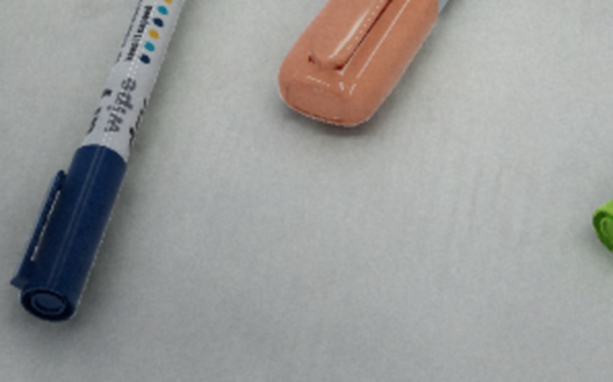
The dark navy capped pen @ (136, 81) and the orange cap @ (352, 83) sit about 5.3 cm from each other.
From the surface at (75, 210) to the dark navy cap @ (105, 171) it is 1.4 cm.
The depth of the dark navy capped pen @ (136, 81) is 33.9 cm.
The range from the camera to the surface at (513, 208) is 31.7 cm.
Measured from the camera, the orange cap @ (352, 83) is 32.6 cm away.
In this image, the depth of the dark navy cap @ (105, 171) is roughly 31.7 cm.
